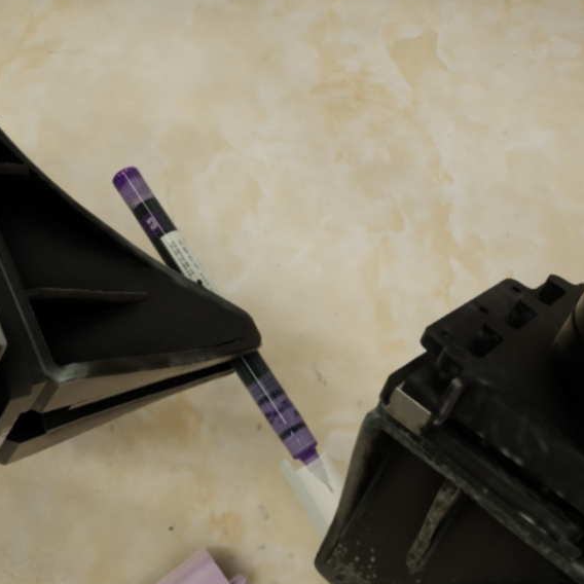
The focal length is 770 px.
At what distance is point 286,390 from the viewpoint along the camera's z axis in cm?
32.6

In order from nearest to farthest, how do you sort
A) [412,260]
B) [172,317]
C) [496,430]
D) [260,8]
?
[496,430], [172,317], [412,260], [260,8]

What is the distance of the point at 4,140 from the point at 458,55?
0.278 m

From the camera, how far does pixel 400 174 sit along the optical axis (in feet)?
1.235

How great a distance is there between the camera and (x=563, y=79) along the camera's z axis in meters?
0.405

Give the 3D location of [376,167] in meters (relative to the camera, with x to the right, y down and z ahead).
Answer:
(0.042, -0.062, 0.378)

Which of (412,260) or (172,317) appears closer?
(172,317)

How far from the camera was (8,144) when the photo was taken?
207 millimetres

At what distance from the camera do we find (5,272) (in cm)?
18.5

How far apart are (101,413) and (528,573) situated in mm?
122

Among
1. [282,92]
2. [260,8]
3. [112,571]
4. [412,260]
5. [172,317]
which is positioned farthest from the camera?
[260,8]

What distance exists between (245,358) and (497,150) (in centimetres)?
20.7

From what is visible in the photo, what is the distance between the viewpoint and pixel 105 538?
0.298m

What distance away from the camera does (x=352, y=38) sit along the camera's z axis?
41.7 centimetres

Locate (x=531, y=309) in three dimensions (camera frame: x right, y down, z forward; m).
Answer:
(0.057, 0.004, 0.182)

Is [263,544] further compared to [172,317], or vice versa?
[263,544]

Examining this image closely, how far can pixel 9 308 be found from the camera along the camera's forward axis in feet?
0.596

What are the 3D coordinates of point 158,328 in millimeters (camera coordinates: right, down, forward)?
(-38, 10, 220)

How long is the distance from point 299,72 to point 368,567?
27.4 centimetres

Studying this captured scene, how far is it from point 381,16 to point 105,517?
297 mm

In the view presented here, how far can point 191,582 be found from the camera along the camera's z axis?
26.8 cm

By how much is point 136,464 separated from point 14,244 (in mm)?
132
